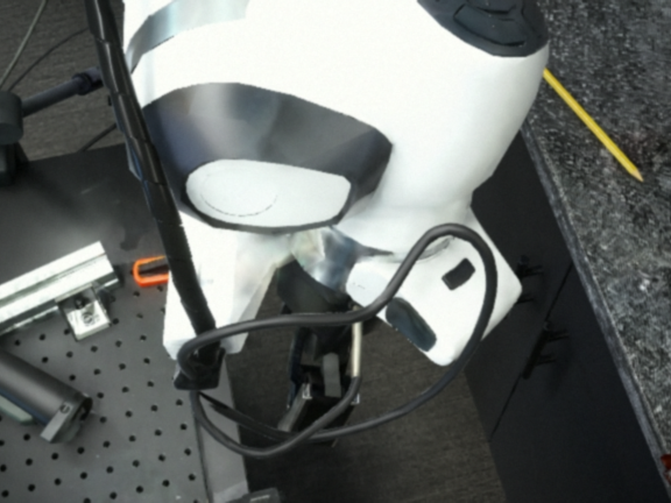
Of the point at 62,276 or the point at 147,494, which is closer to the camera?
the point at 147,494

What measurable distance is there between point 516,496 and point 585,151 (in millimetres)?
716

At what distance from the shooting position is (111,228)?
1.066 metres

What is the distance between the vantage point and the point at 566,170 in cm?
96.8

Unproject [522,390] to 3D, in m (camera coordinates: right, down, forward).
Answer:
(0.253, 0.189, 1.324)

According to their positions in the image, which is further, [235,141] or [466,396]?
[466,396]

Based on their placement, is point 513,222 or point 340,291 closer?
point 340,291

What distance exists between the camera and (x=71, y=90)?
98.6 cm

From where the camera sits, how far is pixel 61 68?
210.9 cm

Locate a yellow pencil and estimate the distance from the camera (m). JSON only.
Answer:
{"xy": [553, 83], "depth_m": 1.006}

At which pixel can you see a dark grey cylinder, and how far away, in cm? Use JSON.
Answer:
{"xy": [12, 397], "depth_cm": 92.8}

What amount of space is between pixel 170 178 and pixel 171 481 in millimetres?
593

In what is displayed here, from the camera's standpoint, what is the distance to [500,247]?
1.265 metres

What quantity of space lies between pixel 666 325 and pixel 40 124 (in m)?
1.516

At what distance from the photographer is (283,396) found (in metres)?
1.768

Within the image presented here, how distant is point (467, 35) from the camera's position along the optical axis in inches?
14.78

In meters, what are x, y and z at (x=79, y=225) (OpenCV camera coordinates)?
(-0.282, -0.029, 1.068)

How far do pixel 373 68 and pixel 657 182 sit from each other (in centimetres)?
64.8

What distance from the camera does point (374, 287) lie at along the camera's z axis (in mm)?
487
